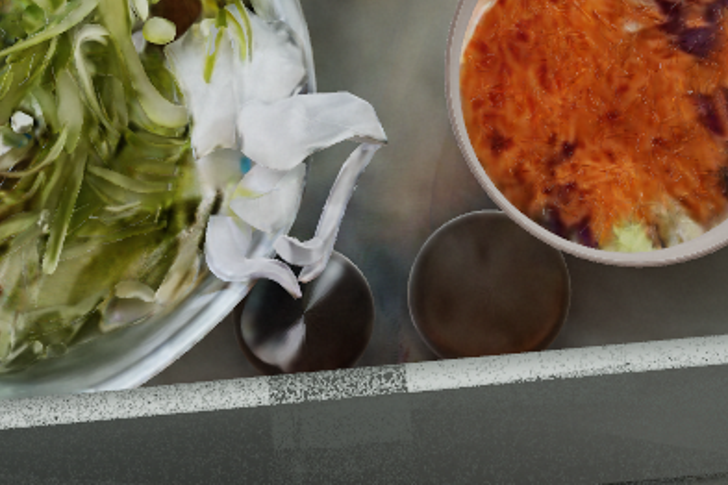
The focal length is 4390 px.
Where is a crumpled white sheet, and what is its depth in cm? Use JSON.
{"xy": [208, 73], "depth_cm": 302.0}
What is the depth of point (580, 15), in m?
3.058
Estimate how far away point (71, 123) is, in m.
2.992
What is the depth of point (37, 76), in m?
2.988
